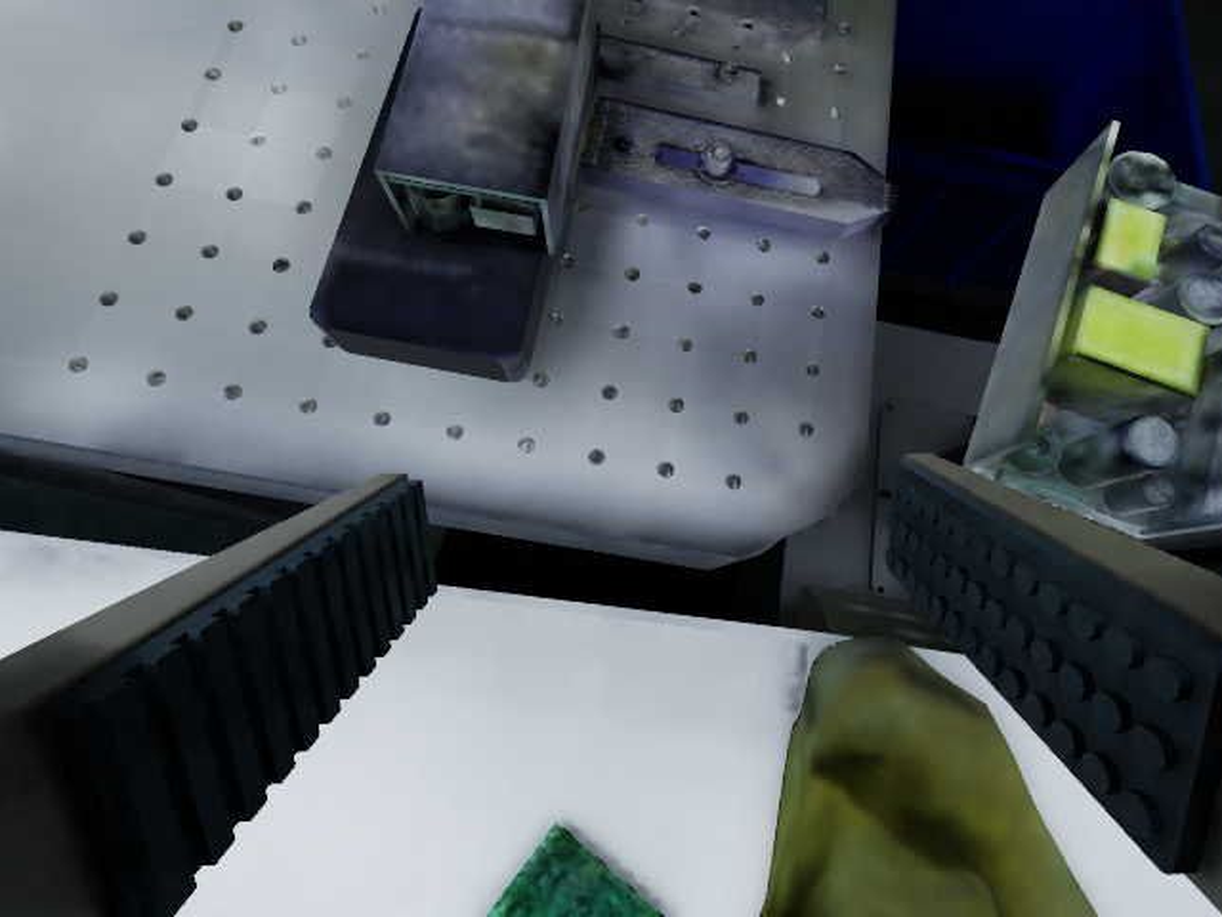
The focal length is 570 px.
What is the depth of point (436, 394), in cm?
20.4
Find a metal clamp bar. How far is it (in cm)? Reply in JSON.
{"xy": [703, 182], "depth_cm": 22.8}
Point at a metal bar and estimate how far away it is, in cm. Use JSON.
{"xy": [715, 85], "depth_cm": 24.5}
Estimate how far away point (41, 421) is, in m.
0.187
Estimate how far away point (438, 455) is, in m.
0.199
